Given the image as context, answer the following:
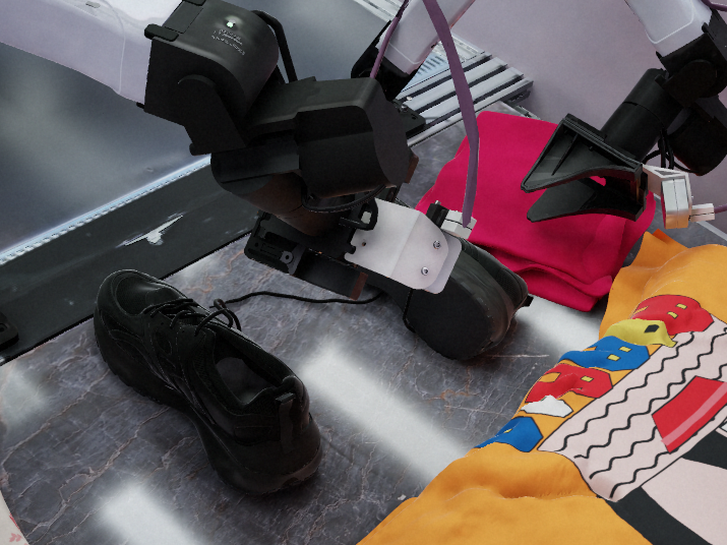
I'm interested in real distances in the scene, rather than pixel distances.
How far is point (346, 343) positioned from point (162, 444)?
0.23 metres

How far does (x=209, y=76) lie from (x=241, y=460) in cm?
39.4

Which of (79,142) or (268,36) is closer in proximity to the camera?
(268,36)

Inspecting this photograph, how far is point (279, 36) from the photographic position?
0.71 meters

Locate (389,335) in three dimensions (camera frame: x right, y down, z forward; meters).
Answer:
(0.028, 0.065, 1.118)

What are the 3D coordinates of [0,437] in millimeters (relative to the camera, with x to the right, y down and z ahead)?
(-323, 147, 951)

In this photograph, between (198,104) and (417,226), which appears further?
(417,226)

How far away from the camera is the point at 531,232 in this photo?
122.2cm

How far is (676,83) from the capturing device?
1116mm

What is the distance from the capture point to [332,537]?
0.93 m

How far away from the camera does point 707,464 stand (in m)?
0.87

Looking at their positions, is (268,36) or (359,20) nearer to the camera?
(268,36)

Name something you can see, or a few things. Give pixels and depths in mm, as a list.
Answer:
- black shoe (150, 313): 979 mm

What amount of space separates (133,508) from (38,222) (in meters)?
0.39

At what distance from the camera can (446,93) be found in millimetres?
1472

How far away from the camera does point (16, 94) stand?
1320mm

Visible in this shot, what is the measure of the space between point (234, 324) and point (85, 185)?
26.7 centimetres

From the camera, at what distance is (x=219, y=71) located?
644 mm
